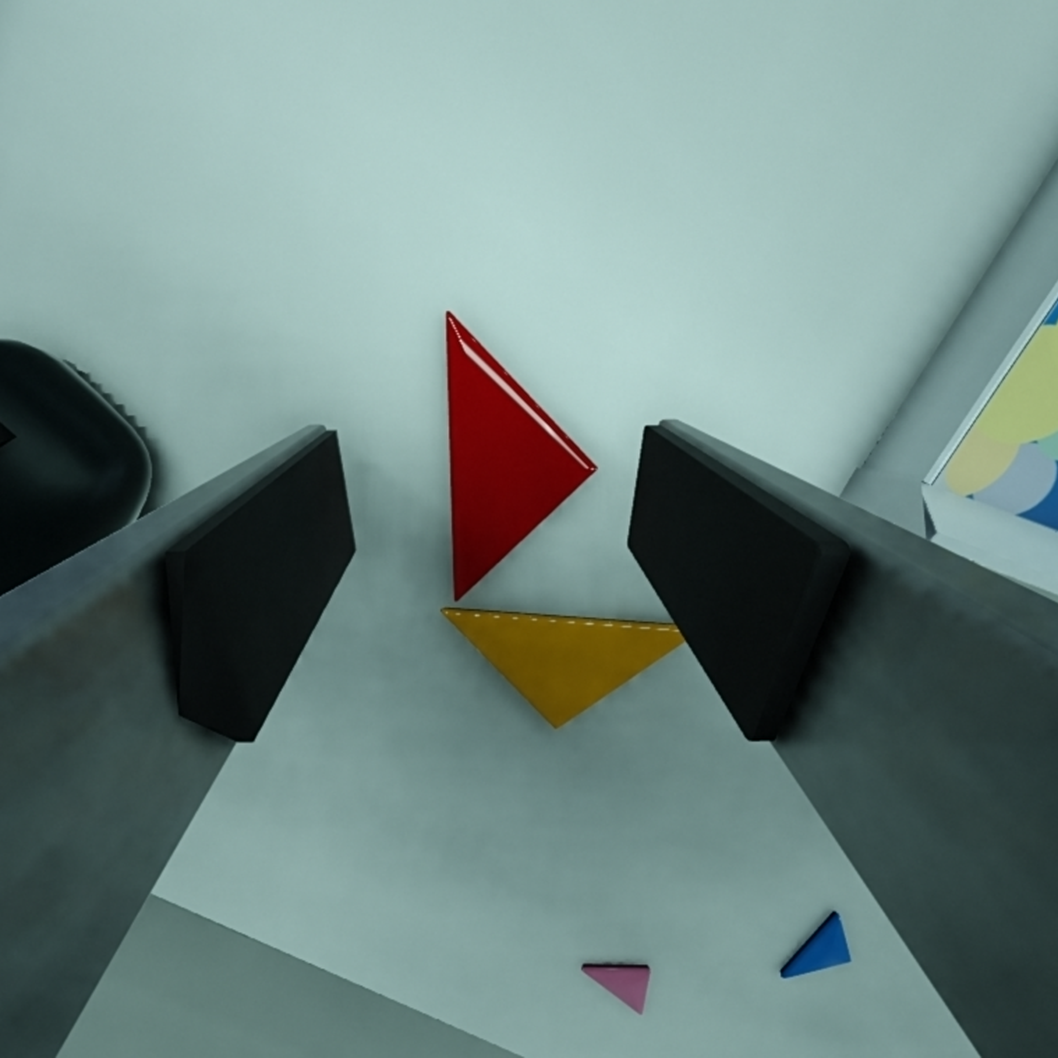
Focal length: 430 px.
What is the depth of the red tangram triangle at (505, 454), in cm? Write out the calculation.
True size ~ 3.7 cm
Edges: (450, 456), (584, 452)
Size in the image = sqrt((584 - 450)**2 + (456 - 452)**2) = 134 px
Distance from the camera = focal length * true size / size in the image = 430 * 3.7 / 134 = 11.9 cm
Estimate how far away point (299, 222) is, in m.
0.109
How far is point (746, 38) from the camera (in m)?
0.098
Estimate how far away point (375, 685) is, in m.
0.146
